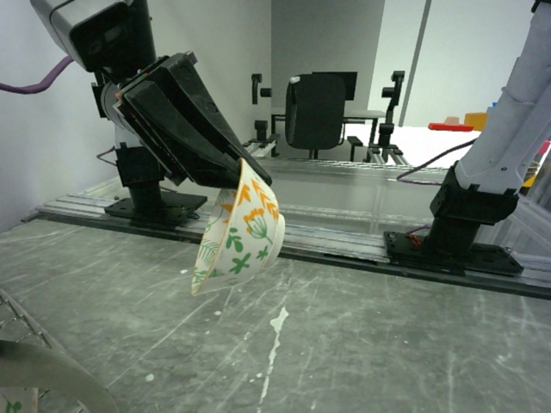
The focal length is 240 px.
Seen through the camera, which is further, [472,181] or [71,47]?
[472,181]

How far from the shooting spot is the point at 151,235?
0.505 meters

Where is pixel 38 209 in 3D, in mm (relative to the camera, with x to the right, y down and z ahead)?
(-579, 7, 591)

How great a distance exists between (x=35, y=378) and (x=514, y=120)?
42.8 centimetres

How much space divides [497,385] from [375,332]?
11.7cm

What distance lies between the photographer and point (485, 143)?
302 mm

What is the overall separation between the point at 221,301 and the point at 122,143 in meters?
0.349

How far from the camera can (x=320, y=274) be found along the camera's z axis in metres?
0.389

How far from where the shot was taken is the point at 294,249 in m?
0.452

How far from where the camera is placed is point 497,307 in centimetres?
33.2

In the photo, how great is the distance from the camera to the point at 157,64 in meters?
0.195

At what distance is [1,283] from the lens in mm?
365

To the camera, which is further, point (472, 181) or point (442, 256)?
point (442, 256)

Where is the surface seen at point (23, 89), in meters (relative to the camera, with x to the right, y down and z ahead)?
(-0.242, -0.112, 0.233)

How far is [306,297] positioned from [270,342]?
85mm

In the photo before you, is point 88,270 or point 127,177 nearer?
point 88,270

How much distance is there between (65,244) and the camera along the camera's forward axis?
0.454 meters
